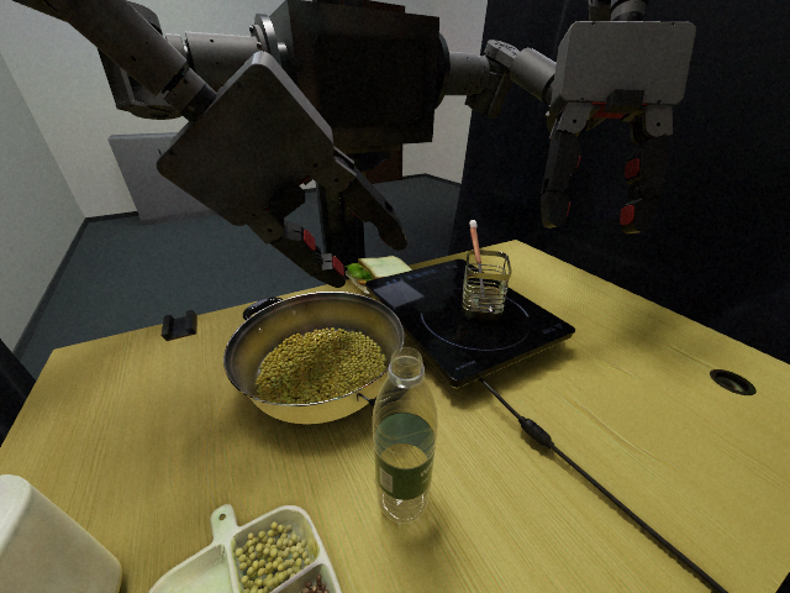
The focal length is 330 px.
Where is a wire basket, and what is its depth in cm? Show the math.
Pixel: (473, 311)
Edges: (464, 282), (508, 287)
Size in the image = √((508 - 464)² + (287 - 282)²) = 44 px
True size ≈ 7.7 cm
Distance from the camera = focal length · true size / size in the image = 330 · 7.7 / 44 = 57.8 cm
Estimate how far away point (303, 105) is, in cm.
34.9
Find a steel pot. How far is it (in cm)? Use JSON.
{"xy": [342, 310], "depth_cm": 64.4}
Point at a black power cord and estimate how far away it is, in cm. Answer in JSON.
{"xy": [527, 424], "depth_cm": 44.7}
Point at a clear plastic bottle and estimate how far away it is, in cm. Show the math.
Pixel: (400, 449)
Edges: (372, 435), (436, 435)
Size in the image = 436 - 372 = 64 px
True size ≈ 5.9 cm
Distance from the camera = focal length · true size / size in the image = 330 · 5.9 / 64 = 30.4 cm
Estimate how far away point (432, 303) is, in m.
0.662
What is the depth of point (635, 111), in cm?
49.8
